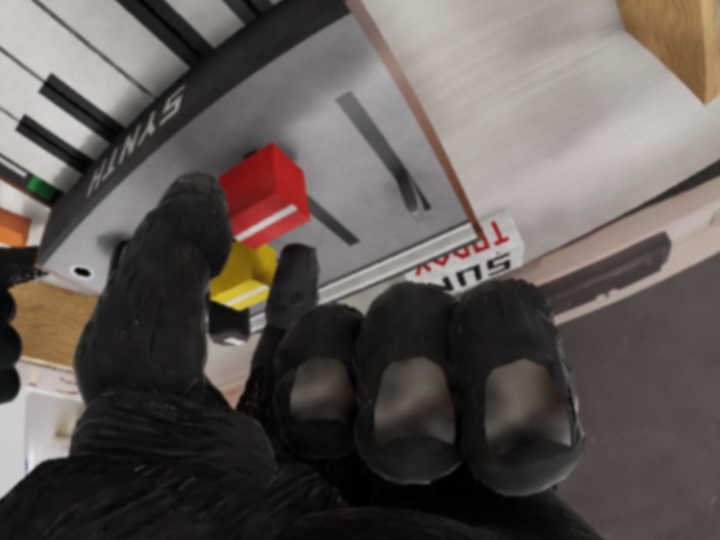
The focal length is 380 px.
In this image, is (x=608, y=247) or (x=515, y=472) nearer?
(x=515, y=472)

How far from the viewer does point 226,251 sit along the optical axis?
8.0 cm

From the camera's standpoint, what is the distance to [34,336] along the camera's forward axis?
25.3 centimetres

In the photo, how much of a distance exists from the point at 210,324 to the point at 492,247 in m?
0.245

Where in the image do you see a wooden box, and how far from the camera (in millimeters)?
(682, 23), 102 millimeters

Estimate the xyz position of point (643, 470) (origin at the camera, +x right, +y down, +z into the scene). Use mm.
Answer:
(341, 252, 323)

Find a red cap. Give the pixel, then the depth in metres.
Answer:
(261, 186), 0.106 metres

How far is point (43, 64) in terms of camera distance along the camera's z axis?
0.288 feet

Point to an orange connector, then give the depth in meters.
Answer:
(17,230), 0.198 meters

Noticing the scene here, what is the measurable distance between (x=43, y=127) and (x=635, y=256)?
585mm

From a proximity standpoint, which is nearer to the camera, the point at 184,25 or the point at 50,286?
the point at 184,25

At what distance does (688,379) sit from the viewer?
0.326 meters

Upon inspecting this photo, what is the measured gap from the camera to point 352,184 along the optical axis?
5.74 inches

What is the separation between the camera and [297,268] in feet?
0.409

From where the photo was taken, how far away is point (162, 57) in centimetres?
10.4

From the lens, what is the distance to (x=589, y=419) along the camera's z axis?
0.385 meters

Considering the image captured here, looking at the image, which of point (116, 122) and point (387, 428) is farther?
point (116, 122)

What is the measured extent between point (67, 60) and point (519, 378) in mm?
158

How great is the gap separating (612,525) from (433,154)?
0.494m

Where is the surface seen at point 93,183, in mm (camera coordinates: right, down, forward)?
(-109, -34, 125)
